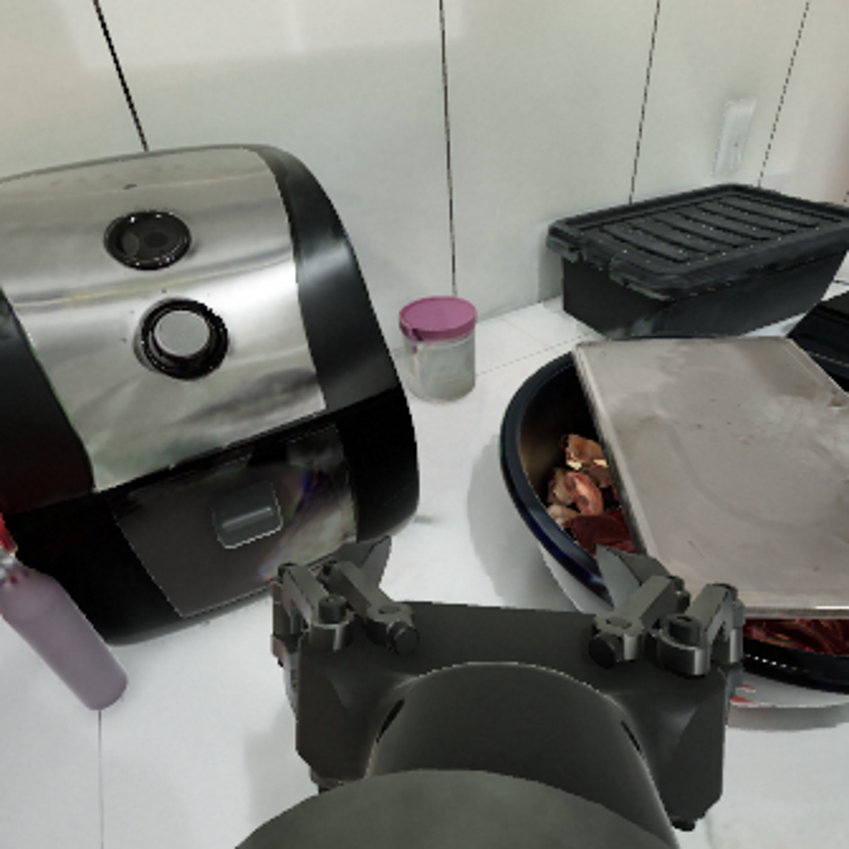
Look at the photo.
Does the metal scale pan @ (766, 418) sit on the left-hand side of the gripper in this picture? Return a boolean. false
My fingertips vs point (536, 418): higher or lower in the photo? lower
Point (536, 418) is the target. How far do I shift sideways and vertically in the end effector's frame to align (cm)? 5.2 right / 3.1 up
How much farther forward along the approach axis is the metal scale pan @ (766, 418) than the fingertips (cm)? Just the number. 24.6
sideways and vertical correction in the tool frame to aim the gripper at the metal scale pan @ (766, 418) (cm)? 23.9 right / 3.8 up
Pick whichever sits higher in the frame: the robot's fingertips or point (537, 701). the robot's fingertips
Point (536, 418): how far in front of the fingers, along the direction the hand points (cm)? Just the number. 31.8
